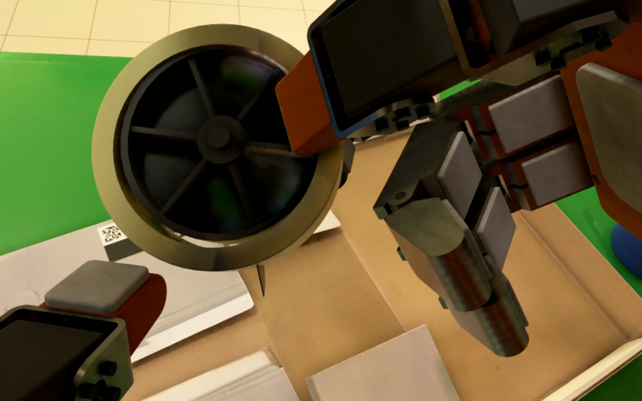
1. what is distance of the thick round disc near column 191, row 98 to the camera
A. 21 centimeters B. 42 centimeters
A
2. How far from the camera would you say the point at column 239, row 111 is?
A. 20 centimeters B. 13 centimeters
A
3. What depth would a depth sensor at the camera report for the point at column 440, row 102?
A. 12 centimeters B. 26 centimeters
B
4. distance from camera to the point at column 24, row 95?
A. 57 centimeters B. 89 centimeters
A
